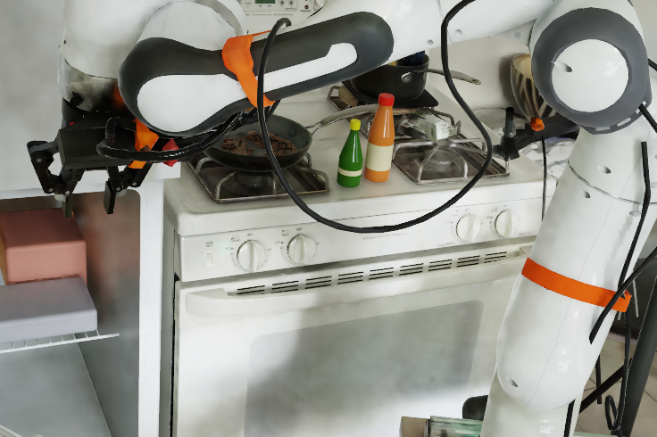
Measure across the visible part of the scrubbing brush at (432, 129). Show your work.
Physical size ≈ 10.2 cm
Opposite edges: (404, 119), (451, 136)
Apparent size = √((451 − 404)² + (136 − 119)²) = 50 px
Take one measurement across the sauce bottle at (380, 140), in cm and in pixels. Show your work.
Physical size ≈ 16.7 cm
Opposite edges: (375, 181), (387, 93)
Apparent size = √((387 − 375)² + (181 − 93)²) = 89 px
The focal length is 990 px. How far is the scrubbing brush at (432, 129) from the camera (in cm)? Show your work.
Depth = focal length × physical size / apparent size = 990 × 10.2 / 50 = 202.0 cm
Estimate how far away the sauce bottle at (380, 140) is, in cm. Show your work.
Depth = focal length × physical size / apparent size = 990 × 16.7 / 89 = 185.8 cm
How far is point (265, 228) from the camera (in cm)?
169.0
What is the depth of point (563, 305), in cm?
103.2
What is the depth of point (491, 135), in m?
2.135
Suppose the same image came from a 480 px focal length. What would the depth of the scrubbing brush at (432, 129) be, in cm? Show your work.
Depth = focal length × physical size / apparent size = 480 × 10.2 / 50 = 97.9 cm
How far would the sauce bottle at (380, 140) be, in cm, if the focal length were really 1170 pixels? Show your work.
Depth = focal length × physical size / apparent size = 1170 × 16.7 / 89 = 219.5 cm
